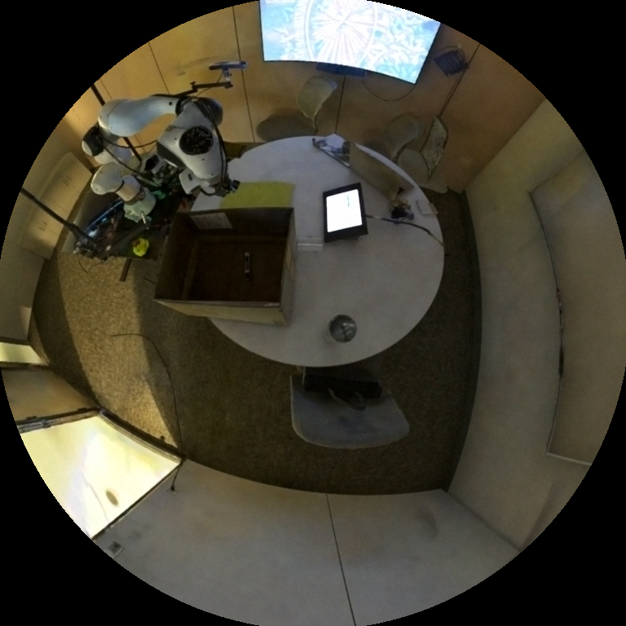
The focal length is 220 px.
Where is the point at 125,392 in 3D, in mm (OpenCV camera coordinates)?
(-1729, 731, 1393)

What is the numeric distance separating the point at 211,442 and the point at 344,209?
1826 millimetres

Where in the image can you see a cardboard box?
(209, 283)

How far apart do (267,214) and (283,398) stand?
124.4cm

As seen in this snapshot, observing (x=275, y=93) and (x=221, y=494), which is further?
(x=275, y=93)

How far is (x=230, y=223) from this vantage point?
0.747m

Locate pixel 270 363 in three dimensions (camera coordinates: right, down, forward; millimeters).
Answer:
(-309, 368, 1530)

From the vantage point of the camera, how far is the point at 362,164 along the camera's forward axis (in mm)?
916

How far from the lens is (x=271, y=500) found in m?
1.143

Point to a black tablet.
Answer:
(347, 203)

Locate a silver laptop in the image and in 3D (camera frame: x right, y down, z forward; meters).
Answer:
[394, 180], at (0.381, -0.617, 0.840)

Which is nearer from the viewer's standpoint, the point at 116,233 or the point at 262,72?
the point at 116,233

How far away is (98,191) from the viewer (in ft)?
1.598

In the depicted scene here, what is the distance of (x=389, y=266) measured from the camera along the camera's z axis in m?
0.933

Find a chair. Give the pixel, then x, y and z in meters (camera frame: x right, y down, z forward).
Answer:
[321, 91], at (0.068, -1.768, 1.106)

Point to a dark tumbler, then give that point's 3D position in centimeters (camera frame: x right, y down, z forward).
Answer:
(337, 329), at (7.4, 4.9, 64.4)

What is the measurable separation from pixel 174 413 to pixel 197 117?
189.1 centimetres

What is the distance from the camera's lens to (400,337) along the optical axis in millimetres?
880

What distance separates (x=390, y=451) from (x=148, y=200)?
2.339 m

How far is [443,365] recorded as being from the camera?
1.591m

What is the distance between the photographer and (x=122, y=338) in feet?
4.841

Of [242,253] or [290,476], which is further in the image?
[290,476]
